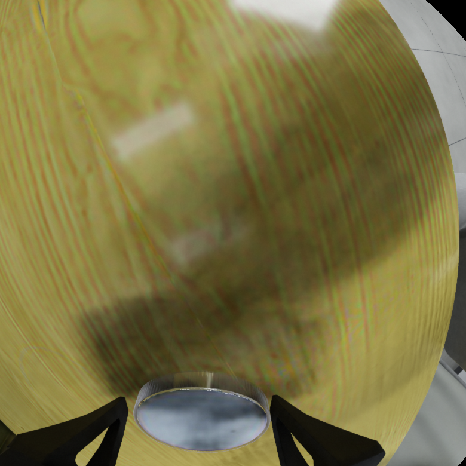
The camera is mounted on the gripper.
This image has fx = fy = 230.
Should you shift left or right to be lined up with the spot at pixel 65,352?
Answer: In this image, the spot at pixel 65,352 sits on the gripper's left.
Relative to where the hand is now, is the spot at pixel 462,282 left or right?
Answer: Relative to the end effector, the spot at pixel 462,282 falls on the right.
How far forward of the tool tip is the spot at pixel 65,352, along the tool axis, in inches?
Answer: The spot at pixel 65,352 lies ahead of the gripper tips, along the gripper axis, by 0.2 inches.
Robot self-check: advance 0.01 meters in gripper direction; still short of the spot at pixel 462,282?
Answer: Yep.
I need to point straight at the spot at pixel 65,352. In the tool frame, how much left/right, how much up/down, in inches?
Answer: The alignment correction needed for the spot at pixel 65,352 in the gripper frame is 3.3 inches left and 1.1 inches up.
